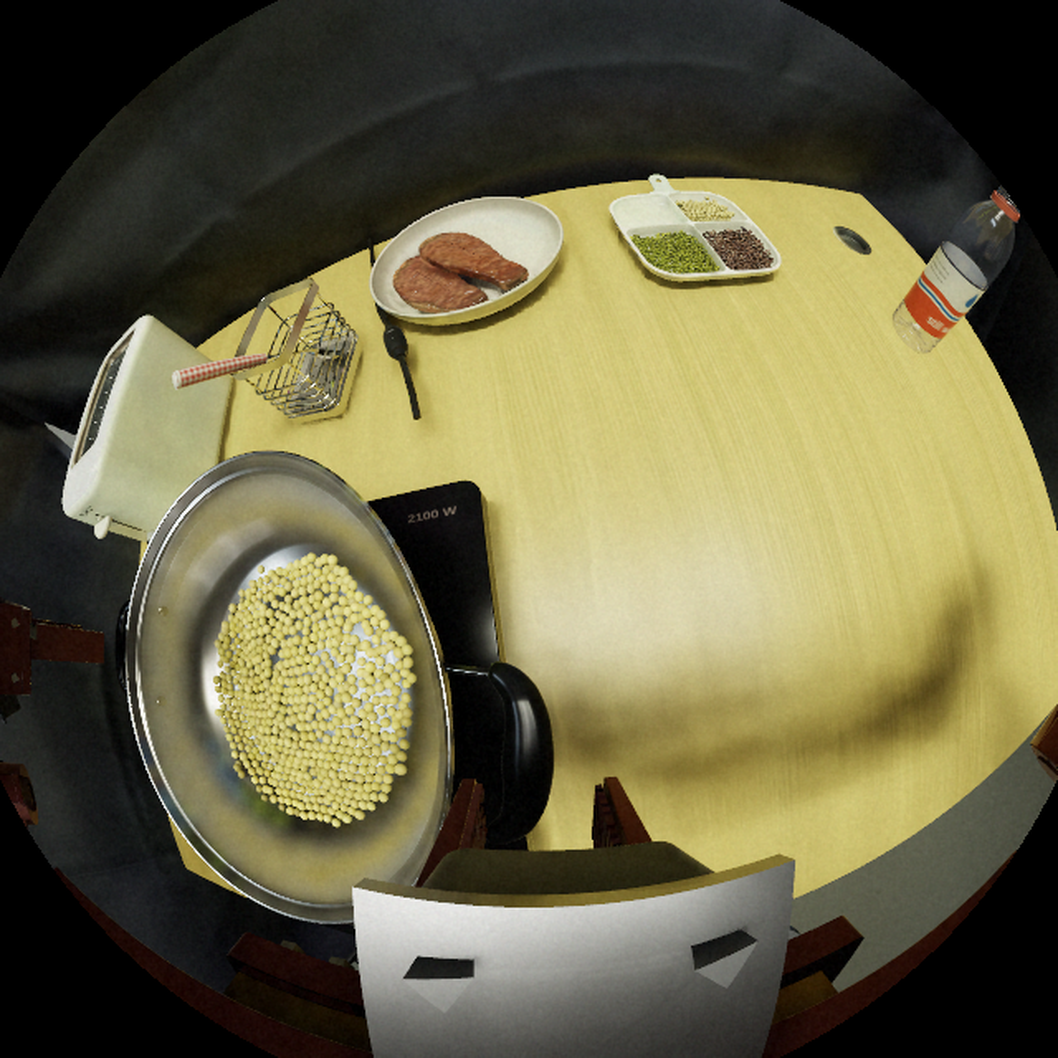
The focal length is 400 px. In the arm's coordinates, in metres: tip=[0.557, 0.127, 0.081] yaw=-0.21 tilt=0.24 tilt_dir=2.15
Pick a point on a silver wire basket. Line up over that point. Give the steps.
Silver wire basket: pixel (354, 347)
Where the gripper would land: (574, 707)
Gap right in the picture ≈ -0.204 m
Gap up in the picture ≈ 0.314 m
Picture right, in the arm's axes = (cos(yaw), sin(yaw)) = (cos(-0.21), sin(-0.21)) = (0.978, -0.208)
Picture up, in the arm's axes = (-sin(yaw), cos(yaw)) = (0.208, 0.978)
Move = gap right × picture right + gap up × picture up = -0.204 × (0.978, -0.208) + 0.314 × (0.208, 0.978) = (-0.134, 0.350) m
New position = tip + move = (0.557, 0.127) + (-0.134, 0.350) = (0.423, 0.477) m
Distance to move = √((-0.134)² + 0.350²) = 0.375 m
Lined up before moving (within 0.02 m)? 0.375 ≥ 0.02, so no
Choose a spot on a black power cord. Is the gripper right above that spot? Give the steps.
Black power cord: pixel (397, 336)
Where the gripper would land: (574, 707)
Gap right in the picture ≈ -0.142 m
Gap up in the picture ≈ 0.297 m
Picture right, in the arm's axes = (cos(yaw), sin(yaw)) = (cos(-0.21), sin(-0.21)) = (0.978, -0.208)
Picture up, in the arm's axes = (-sin(yaw), cos(yaw)) = (0.208, 0.978)
Move = gap right × picture right + gap up × picture up = -0.142 × (0.978, -0.208) + 0.297 × (0.208, 0.978) = (-0.077, 0.320) m
New position = tip + move = (0.557, 0.127) + (-0.077, 0.320) = (0.480, 0.447) m
Distance to move = √((-0.077)² + 0.320²) = 0.329 m
Lined up (within 0.02 m)? 0.329 ≥ 0.02, so no
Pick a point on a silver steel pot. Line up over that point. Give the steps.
Silver steel pot: pixel (164, 612)
Where the gripper would land: (574, 707)
Gap right in the picture ≈ -0.293 m
Gap up in the picture ≈ 0.046 m
Picture right, in the arm's axes = (cos(yaw), sin(yaw)) = (cos(-0.21), sin(-0.21)) = (0.978, -0.208)
Picture up, in the arm's axes = (-sin(yaw), cos(yaw)) = (0.208, 0.978)
Move = gap right × picture right + gap up × picture up = -0.293 × (0.978, -0.208) + 0.046 × (0.208, 0.978) = (-0.277, 0.106) m
New position = tip + move = (0.557, 0.127) + (-0.277, 0.106) = (0.280, 0.233) m
Distance to move = √((-0.277)² + 0.106²) = 0.297 m
Lined up before moving (within 0.02 m)? 0.297 ≥ 0.02, so no
